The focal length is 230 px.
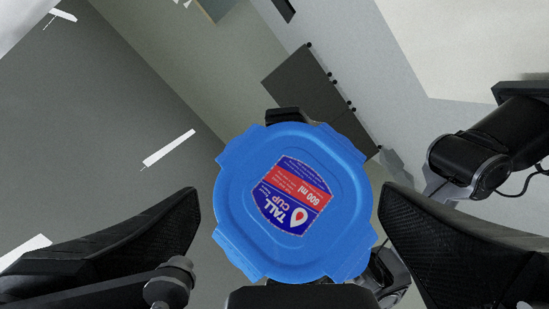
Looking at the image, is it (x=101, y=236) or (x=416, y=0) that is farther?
(x=416, y=0)

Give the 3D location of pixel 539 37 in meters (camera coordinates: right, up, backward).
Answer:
(0.381, 0.168, -0.328)

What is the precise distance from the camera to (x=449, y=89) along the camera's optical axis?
0.56 meters

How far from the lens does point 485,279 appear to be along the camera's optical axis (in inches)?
2.42

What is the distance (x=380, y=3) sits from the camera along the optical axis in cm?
55.6

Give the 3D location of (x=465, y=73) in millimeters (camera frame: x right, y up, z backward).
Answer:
(405, 172, -485)

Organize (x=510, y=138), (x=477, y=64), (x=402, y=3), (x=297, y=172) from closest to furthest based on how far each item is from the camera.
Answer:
(x=297, y=172) < (x=510, y=138) < (x=477, y=64) < (x=402, y=3)

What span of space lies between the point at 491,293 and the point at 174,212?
0.11m

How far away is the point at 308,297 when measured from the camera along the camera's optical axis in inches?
1.14

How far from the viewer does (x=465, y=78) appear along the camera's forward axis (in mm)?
494

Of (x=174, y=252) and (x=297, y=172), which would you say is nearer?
(x=174, y=252)

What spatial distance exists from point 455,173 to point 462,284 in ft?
1.21

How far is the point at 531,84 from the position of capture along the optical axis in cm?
34.4

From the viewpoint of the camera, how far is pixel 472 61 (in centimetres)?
45.1

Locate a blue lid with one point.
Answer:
(300,194)

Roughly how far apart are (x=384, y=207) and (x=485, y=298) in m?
0.06

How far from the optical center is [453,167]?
360 mm

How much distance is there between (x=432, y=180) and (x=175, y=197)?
43.2cm
